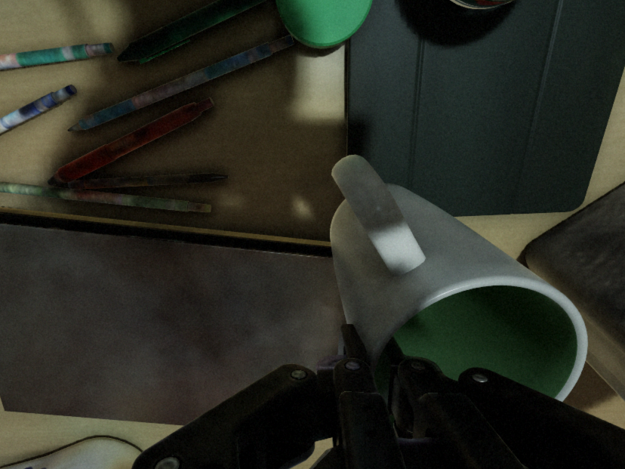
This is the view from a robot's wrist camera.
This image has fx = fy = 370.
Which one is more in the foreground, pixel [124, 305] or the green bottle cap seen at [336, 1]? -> green bottle cap seen at [336, 1]
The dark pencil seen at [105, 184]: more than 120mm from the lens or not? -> yes
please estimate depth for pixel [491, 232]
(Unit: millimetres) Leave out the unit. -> 333
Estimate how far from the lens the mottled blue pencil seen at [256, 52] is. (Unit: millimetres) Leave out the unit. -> 260
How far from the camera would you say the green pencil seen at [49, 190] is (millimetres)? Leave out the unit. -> 295
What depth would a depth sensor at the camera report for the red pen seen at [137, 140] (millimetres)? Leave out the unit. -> 278
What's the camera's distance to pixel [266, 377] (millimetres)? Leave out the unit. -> 111
